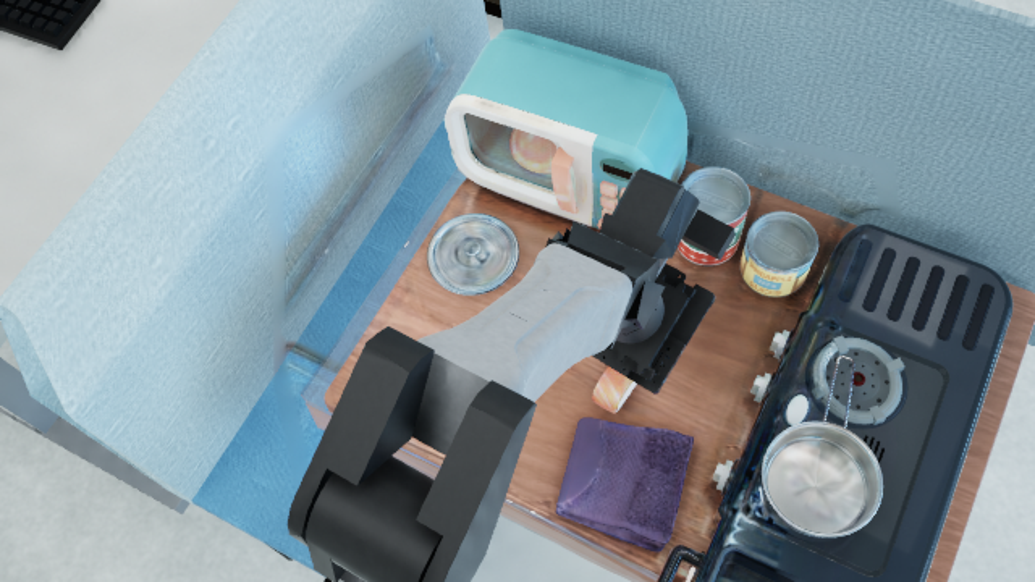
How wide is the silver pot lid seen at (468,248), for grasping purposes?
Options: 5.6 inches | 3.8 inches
3.8 inches
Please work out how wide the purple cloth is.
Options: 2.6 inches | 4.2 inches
4.2 inches
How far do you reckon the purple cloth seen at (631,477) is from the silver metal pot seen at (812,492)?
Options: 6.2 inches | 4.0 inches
6.2 inches
